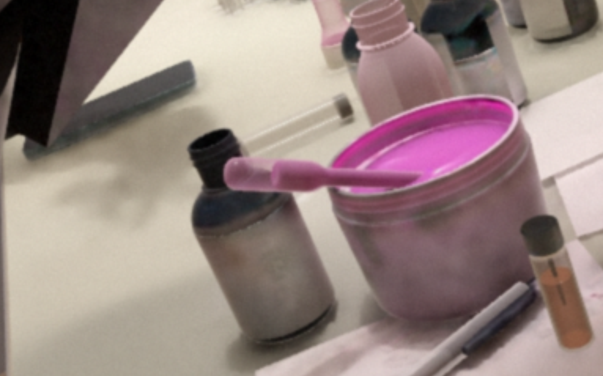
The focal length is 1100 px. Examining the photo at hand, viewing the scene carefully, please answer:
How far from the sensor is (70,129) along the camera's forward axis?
3.157ft

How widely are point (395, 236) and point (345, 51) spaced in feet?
0.734

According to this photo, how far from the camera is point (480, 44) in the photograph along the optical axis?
63.1cm

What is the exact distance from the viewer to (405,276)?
473 mm

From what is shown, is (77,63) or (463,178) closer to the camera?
(77,63)

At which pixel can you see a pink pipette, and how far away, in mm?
[257, 175], 461 mm

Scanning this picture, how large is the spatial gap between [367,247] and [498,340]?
6.9 cm

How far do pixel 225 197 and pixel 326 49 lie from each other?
382 millimetres

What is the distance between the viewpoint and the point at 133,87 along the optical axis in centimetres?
101.3

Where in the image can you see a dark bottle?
(262,268)

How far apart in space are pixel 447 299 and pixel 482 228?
0.117 ft

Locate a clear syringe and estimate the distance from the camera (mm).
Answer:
(268, 142), 739 mm

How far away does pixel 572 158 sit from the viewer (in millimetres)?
566

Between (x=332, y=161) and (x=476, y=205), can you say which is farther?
(x=332, y=161)

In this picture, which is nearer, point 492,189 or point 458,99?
point 492,189

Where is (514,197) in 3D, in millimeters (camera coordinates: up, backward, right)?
(-4, -463, 90)

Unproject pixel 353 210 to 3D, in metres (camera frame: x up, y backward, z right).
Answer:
(-0.009, -0.472, 0.022)

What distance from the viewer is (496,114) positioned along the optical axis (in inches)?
20.02

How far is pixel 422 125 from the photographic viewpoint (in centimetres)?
53.3

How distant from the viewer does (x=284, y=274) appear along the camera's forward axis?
503 millimetres
